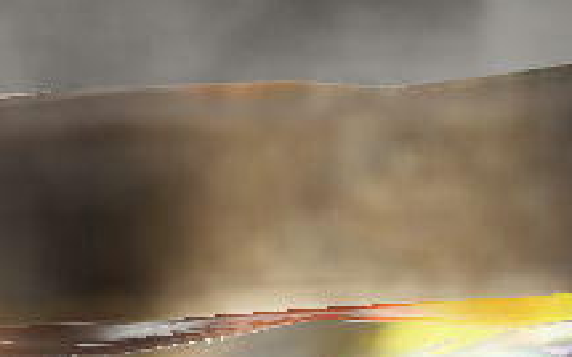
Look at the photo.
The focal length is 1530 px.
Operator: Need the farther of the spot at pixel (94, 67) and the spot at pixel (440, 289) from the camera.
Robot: the spot at pixel (94, 67)
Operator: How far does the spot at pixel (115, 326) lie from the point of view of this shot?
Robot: 2.7 inches
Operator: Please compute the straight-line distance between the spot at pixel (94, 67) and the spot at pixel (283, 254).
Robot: 2.2 inches
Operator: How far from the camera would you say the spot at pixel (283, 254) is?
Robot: 2.8 inches
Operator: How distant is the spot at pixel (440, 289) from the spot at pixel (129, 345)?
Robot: 0.6 inches
